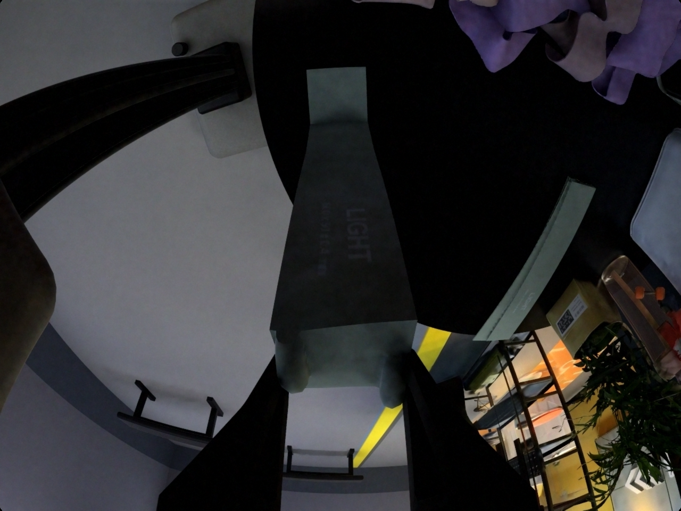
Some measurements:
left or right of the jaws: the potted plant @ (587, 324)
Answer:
right
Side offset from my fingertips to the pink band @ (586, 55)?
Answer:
20.6cm right
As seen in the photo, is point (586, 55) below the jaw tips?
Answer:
no
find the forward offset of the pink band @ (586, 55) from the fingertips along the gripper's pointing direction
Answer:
15.0cm
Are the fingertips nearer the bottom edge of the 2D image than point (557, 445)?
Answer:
no
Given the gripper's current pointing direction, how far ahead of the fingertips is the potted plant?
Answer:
12.0cm
